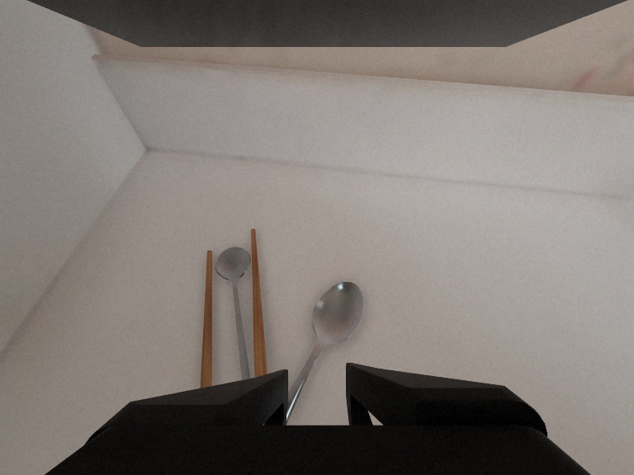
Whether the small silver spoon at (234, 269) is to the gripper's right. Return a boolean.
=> False
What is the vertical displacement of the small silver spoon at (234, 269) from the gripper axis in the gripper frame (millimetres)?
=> 33 mm up.
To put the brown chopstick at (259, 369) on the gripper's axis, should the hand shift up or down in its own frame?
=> Down.
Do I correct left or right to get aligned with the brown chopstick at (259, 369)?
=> Left.
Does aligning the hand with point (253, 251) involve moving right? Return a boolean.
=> False
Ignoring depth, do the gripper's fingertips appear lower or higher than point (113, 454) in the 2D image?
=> Higher.
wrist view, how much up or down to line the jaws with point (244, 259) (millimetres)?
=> 42 mm up.
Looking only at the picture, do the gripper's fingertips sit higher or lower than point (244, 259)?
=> Lower.
